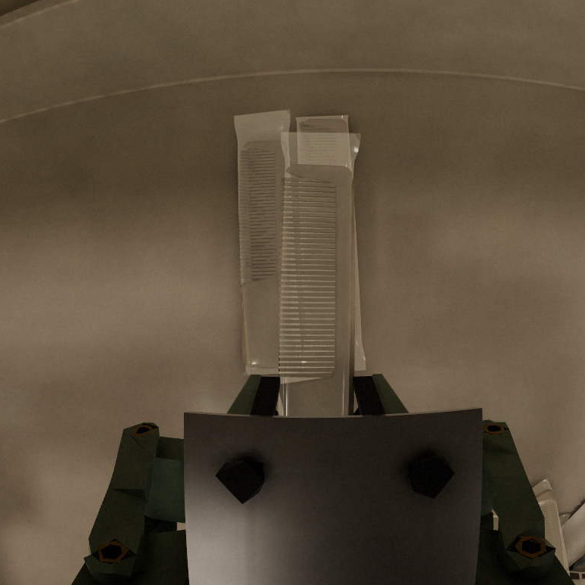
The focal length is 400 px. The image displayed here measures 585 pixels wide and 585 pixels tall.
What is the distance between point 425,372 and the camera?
0.223 m

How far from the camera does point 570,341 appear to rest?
219 mm

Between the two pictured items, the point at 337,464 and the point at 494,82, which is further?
the point at 494,82

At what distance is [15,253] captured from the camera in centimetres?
24.2

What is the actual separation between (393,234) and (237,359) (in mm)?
119

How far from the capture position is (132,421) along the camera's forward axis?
0.752 feet

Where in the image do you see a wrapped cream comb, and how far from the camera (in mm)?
(315, 368), 151 mm

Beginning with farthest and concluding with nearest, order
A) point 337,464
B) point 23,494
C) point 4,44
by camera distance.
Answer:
point 23,494
point 4,44
point 337,464

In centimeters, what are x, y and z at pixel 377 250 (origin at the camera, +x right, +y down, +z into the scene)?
(5.0, -2.5, 22.9)

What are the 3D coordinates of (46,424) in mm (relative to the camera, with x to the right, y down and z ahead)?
(-172, 95, 232)

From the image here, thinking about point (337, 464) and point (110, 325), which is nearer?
point (337, 464)

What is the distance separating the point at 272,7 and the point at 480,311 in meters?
0.216

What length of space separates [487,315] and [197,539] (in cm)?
23.1

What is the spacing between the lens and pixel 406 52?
0.217 m

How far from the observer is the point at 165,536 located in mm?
67

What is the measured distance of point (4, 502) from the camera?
229 mm

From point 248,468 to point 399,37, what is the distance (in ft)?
0.824

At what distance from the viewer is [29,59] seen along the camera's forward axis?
0.615 feet
